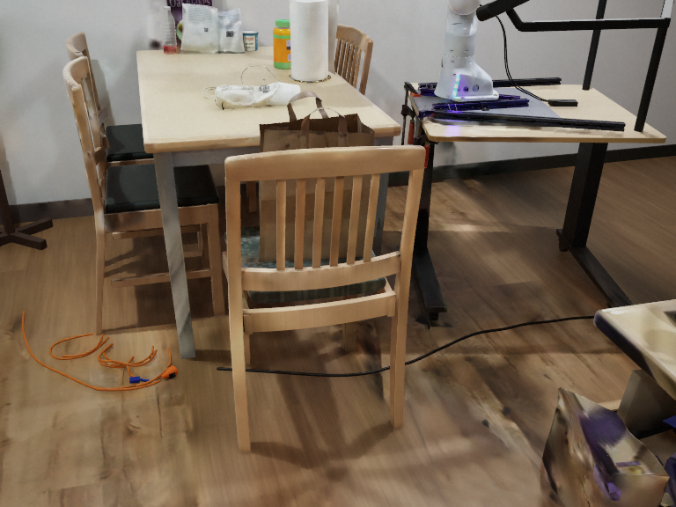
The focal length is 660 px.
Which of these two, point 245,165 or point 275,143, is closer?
point 245,165

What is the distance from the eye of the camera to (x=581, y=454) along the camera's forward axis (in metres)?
1.604

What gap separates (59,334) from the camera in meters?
2.336

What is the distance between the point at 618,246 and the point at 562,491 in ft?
5.340

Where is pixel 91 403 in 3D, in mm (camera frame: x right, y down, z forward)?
(-747, 456, 2018)

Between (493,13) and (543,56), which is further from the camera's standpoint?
(543,56)

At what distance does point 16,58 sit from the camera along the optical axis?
110.78 inches

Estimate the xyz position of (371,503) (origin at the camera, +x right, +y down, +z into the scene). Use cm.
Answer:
(8.7, 64.2, 170.3)

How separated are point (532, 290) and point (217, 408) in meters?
1.361

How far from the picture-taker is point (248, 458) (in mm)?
1834

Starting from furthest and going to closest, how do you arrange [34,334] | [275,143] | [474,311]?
1. [474,311]
2. [34,334]
3. [275,143]

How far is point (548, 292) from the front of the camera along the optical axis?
8.715ft

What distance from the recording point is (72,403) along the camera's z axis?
2017 mm

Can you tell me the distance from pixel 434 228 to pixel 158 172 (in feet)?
5.233

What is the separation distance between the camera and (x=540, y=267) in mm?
2844

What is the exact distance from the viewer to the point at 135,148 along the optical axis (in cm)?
267.9

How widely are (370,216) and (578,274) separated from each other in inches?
60.15
